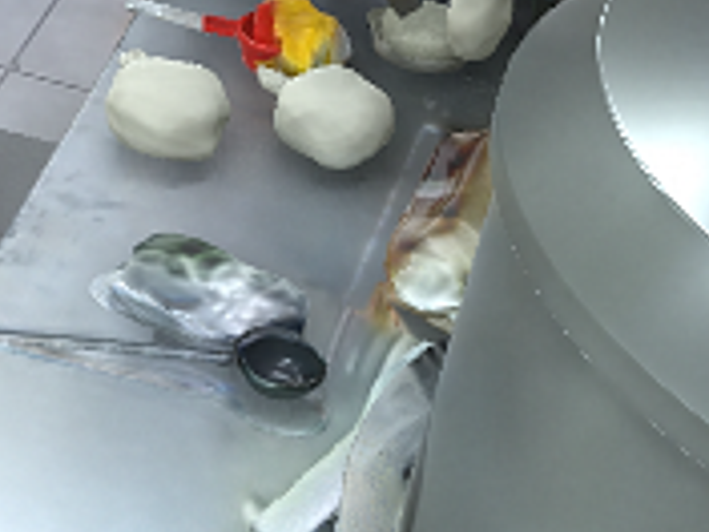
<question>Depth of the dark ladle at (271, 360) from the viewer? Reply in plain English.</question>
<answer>From where the picture was taken, the dark ladle at (271, 360) is about 39.9 in away.</answer>
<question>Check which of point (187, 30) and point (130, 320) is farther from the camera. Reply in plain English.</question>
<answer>Of the two, point (187, 30) and point (130, 320), the farther is point (187, 30).</answer>
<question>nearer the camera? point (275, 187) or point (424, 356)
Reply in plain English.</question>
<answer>Comparing point (275, 187) and point (424, 356), the smaller distance from the camera belongs to point (424, 356).</answer>
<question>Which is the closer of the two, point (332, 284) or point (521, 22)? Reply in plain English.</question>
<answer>Comparing point (332, 284) and point (521, 22), the smaller distance from the camera belongs to point (332, 284).</answer>
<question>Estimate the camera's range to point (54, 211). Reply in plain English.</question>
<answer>The distance between the lens and point (54, 211) is 42.9 in.</answer>
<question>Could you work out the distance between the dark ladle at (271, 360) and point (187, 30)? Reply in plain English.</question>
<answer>Going straight from the dark ladle at (271, 360) to point (187, 30) covers 14.0 in.</answer>
